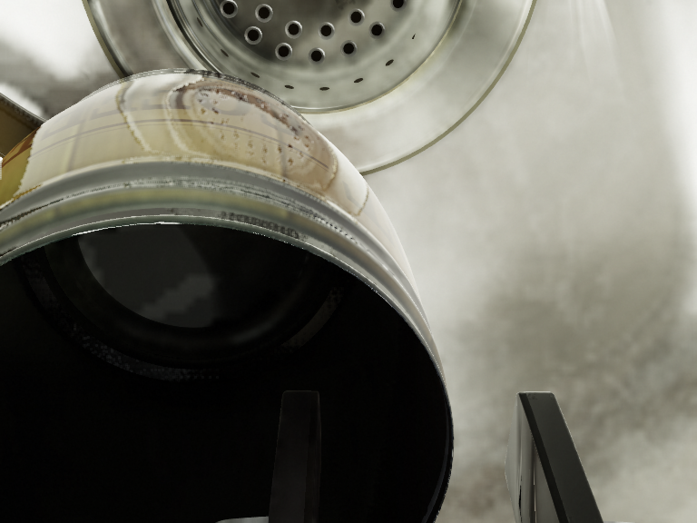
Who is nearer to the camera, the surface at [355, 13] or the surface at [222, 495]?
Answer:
surface at [222, 495]
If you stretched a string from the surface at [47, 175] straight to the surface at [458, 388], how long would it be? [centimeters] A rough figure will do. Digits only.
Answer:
17
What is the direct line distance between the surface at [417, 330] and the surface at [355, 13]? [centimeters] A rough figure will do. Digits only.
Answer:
14
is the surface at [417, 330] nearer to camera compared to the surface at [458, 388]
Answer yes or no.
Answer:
Yes
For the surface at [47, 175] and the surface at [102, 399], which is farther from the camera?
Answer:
surface at [102, 399]
